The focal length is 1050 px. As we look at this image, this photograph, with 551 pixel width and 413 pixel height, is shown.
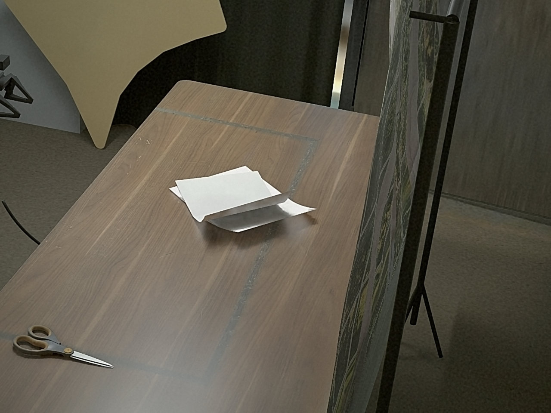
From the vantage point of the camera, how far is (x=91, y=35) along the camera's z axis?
421.9 centimetres

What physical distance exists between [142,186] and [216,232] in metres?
0.262

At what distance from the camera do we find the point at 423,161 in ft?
4.983

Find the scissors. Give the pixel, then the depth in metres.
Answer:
(54,347), 2.007 metres

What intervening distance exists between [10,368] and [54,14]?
2523mm

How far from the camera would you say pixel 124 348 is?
6.694 ft

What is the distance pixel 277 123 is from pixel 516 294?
137.0 centimetres

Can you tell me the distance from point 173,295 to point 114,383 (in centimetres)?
29.7

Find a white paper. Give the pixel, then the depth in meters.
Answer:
(230, 197), 2.541 meters

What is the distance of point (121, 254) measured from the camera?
230.9cm

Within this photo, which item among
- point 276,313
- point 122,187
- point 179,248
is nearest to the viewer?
point 276,313

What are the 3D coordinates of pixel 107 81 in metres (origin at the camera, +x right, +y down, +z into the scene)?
(-0.689, -0.514, 4.306)

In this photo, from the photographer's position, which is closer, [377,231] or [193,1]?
[377,231]

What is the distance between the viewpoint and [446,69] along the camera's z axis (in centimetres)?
144.2

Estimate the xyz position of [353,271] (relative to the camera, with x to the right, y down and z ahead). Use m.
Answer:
(0.124, 0.103, 1.668)

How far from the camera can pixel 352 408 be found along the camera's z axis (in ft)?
7.244

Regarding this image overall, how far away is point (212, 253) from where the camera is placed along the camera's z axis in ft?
7.684

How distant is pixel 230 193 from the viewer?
255.5 centimetres

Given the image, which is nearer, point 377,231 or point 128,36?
point 377,231
